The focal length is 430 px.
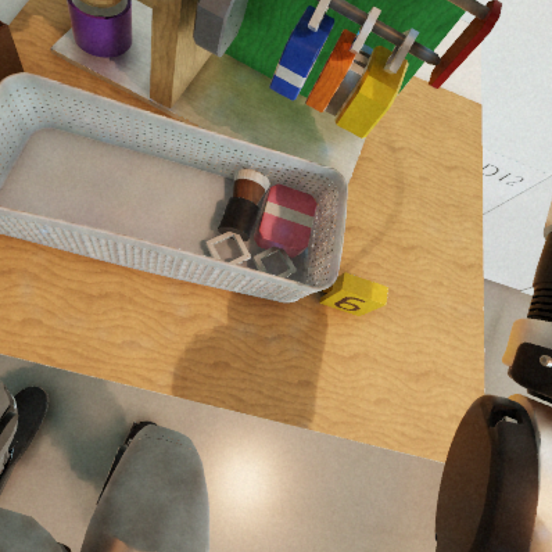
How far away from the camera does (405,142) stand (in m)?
0.427

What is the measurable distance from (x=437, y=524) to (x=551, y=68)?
0.660 metres

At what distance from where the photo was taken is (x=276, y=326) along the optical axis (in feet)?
1.131

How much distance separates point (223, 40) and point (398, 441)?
0.312m

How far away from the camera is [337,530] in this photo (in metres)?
1.074

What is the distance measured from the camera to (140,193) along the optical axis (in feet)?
1.112

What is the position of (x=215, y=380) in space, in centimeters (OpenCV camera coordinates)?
(-4.0, 6.7, 32.4)

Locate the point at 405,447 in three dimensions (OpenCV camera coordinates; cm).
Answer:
(9.8, 12.1, 34.9)

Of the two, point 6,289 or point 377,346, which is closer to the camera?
point 6,289

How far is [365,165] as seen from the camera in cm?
40.6

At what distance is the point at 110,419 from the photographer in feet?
3.303

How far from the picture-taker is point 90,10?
349 millimetres

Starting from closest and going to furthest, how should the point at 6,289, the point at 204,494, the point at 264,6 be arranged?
the point at 6,289
the point at 264,6
the point at 204,494

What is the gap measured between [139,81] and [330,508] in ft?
3.327

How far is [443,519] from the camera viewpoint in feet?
0.568

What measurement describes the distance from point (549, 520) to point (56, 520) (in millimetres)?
1019

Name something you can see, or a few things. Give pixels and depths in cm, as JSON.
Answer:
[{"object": "blue block", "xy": [301, 63], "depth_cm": 24.5}, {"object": "grey octagonal block", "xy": [212, 9], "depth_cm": 23.6}]

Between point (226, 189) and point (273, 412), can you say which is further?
point (226, 189)
